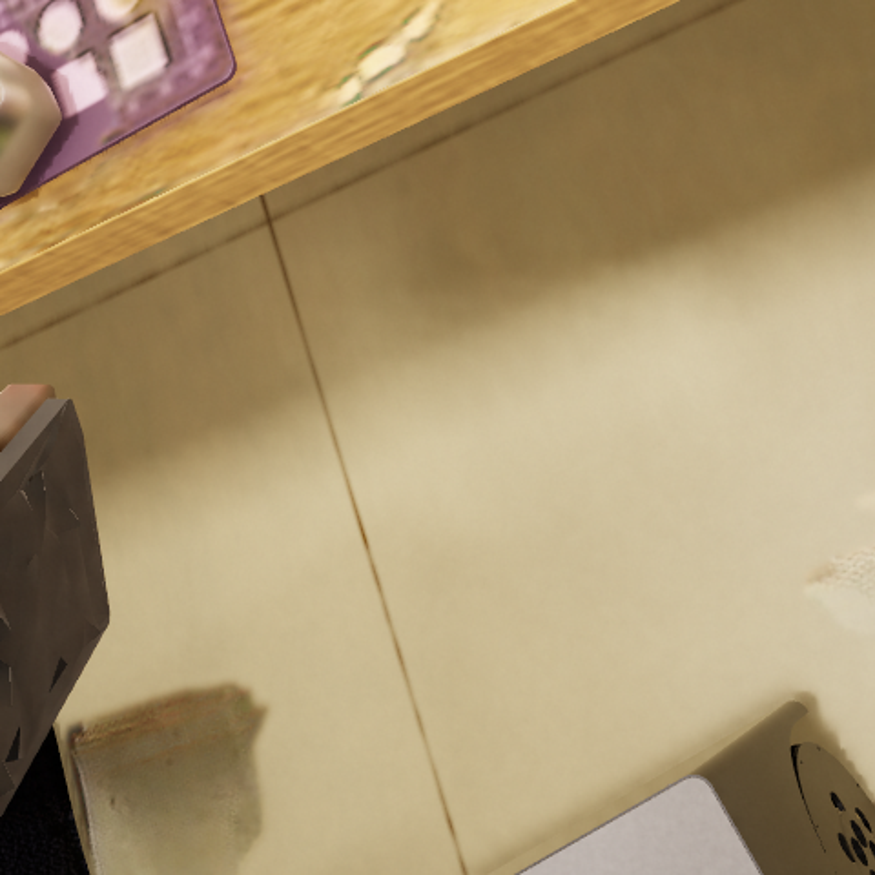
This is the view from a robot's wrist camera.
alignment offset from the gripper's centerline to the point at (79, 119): Left: 12.7 cm, down: 1.7 cm.
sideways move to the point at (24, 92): Left: 13.4 cm.
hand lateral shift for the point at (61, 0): Left: 13.3 cm.
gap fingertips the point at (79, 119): 27.3 cm.
